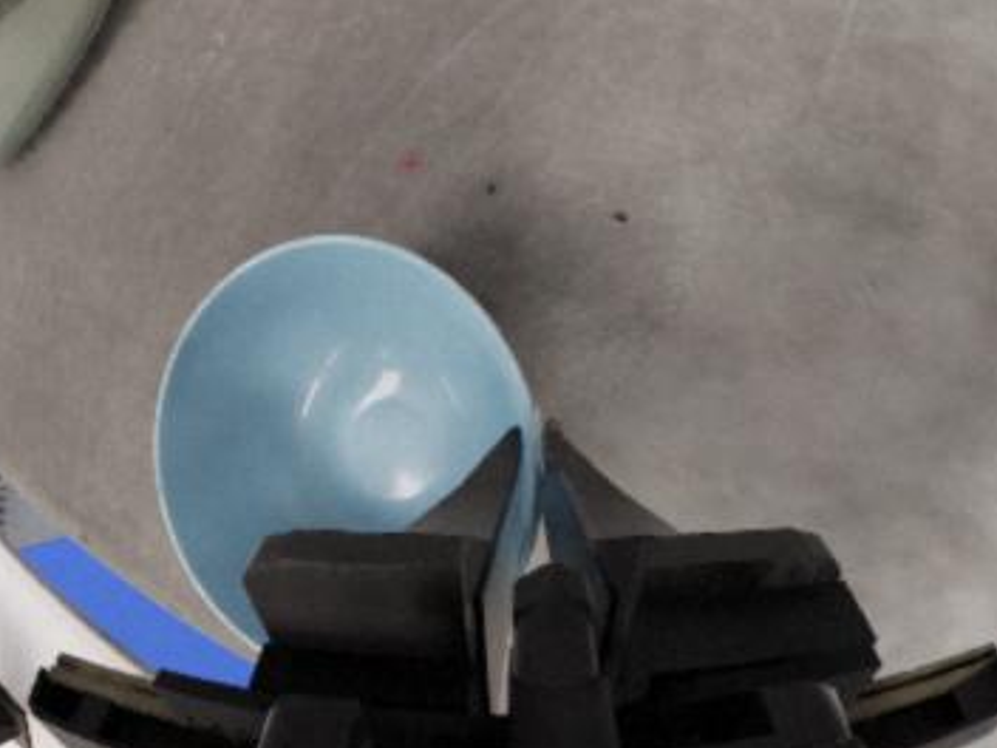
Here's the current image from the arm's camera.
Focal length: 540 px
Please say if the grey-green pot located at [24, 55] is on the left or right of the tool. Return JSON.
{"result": "left"}

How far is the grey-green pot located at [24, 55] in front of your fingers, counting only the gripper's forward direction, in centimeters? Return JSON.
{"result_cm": 14.6}

